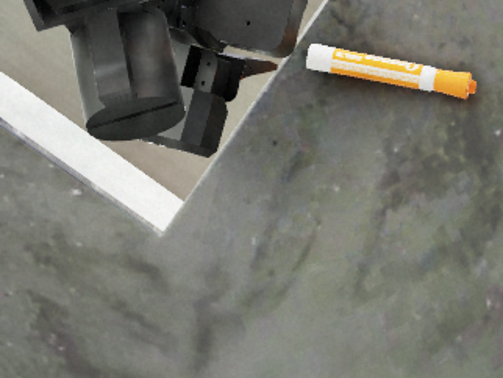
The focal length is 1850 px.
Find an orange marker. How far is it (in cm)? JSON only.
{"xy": [352, 67], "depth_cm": 128.8}
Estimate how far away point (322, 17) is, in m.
1.31
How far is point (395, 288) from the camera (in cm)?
128.2
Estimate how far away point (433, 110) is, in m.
1.29
